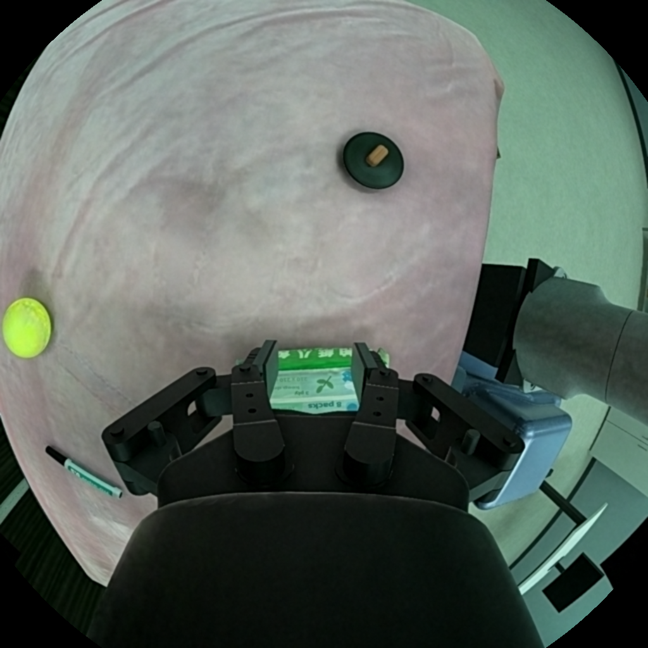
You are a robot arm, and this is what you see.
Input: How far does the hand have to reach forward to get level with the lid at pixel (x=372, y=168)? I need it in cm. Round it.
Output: About 10 centimetres
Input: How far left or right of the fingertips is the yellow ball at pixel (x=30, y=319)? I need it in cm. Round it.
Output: Left by 30 centimetres
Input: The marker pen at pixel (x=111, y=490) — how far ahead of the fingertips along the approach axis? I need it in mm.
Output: About 36 millimetres
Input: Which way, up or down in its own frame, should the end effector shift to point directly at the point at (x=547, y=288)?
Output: Up
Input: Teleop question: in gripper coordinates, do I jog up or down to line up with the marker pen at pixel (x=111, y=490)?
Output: Down
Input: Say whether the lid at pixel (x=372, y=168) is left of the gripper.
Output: No
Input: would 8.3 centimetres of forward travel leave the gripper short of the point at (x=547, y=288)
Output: Yes
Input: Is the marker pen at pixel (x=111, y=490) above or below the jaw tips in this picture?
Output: Below
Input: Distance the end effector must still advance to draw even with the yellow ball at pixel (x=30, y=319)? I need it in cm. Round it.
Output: About 2 centimetres
